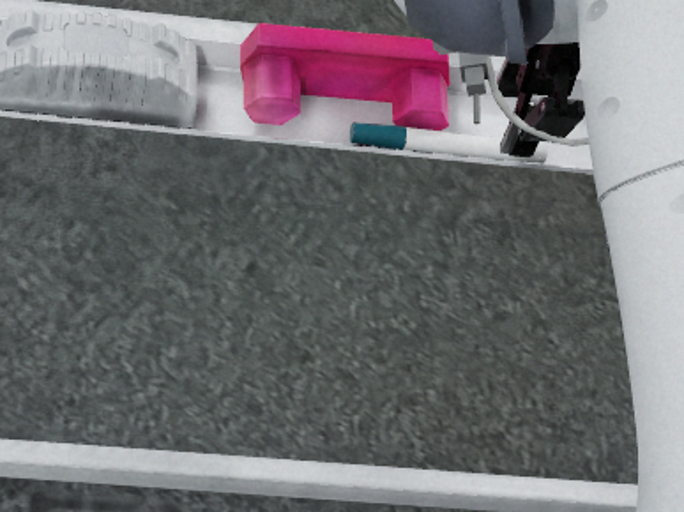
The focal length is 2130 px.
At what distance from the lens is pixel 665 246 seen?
597 millimetres

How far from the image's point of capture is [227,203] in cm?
233.9

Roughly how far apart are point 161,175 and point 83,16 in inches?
37.66

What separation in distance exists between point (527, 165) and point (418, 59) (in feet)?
0.347

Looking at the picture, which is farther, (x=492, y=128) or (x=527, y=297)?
(x=527, y=297)

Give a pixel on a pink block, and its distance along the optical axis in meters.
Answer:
(274, 101), 1.409 meters

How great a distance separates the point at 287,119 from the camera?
4.687ft

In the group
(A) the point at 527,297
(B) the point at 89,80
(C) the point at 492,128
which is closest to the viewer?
(B) the point at 89,80

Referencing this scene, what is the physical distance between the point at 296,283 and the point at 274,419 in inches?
7.68

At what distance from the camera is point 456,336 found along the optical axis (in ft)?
7.432

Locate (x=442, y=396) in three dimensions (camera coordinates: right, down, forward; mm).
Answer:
(104, 145, 2200)

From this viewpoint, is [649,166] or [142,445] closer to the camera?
[649,166]

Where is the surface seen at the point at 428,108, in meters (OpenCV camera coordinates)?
(0.058, -0.099, 1.425)

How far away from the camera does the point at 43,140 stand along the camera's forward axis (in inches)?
92.65

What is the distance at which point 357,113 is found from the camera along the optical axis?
146.2cm

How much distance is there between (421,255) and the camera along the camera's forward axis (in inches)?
92.22

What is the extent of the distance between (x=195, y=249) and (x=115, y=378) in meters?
0.210

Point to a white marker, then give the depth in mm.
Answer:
(449, 143), 1437 mm

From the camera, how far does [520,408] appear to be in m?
2.210
